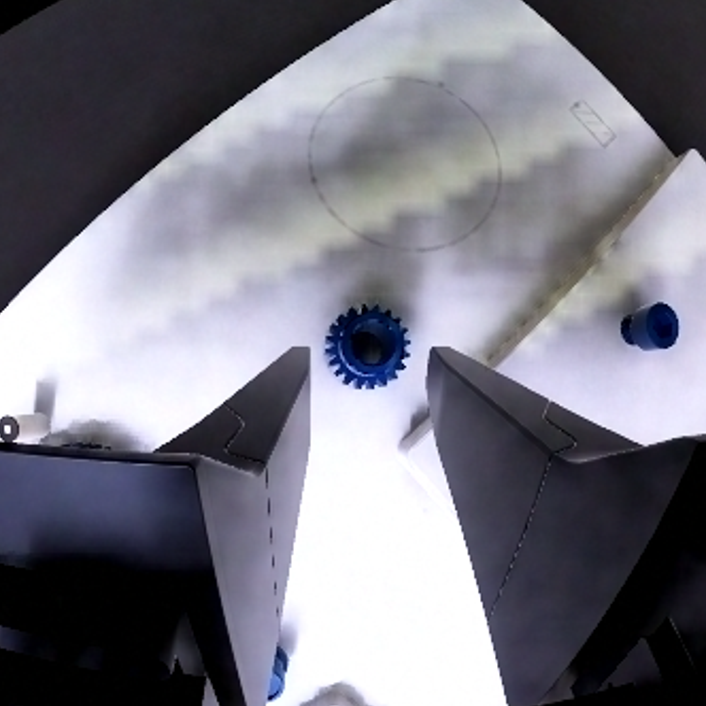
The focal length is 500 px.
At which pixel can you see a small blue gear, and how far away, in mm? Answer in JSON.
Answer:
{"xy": [375, 322], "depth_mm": 123}

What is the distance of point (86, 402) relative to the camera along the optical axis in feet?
0.440

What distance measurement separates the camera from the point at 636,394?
134 mm

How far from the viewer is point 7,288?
0.140 metres

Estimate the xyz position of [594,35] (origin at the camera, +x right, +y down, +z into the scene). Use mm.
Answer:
(104, -131, 165)

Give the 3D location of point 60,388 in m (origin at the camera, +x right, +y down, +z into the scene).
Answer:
(-0.088, 0.011, 0.134)

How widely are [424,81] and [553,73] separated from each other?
0.169 feet

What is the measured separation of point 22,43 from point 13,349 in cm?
13.0

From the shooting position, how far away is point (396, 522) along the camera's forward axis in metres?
0.139

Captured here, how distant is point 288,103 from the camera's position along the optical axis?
5.73 inches

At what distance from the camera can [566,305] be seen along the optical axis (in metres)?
0.134

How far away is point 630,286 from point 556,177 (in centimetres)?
4.4

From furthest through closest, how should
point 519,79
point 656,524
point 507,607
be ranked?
point 519,79 > point 507,607 > point 656,524

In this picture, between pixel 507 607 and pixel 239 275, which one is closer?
pixel 507 607

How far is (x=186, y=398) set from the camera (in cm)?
13.7

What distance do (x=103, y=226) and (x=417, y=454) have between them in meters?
0.114

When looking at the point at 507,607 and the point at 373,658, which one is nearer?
the point at 507,607

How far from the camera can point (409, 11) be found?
0.152 meters
